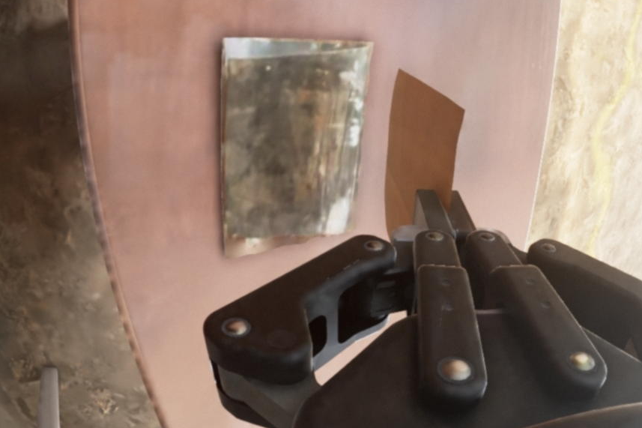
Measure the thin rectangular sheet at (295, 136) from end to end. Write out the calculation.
Physical span ≈ 12.6 cm
Opposite edges: (294, 244), (297, 39)
Span in pixels = √((297 − 294)² + (244 − 39)²) = 205 px
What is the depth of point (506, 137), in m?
0.39
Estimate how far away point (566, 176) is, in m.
1.44
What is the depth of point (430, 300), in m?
0.09
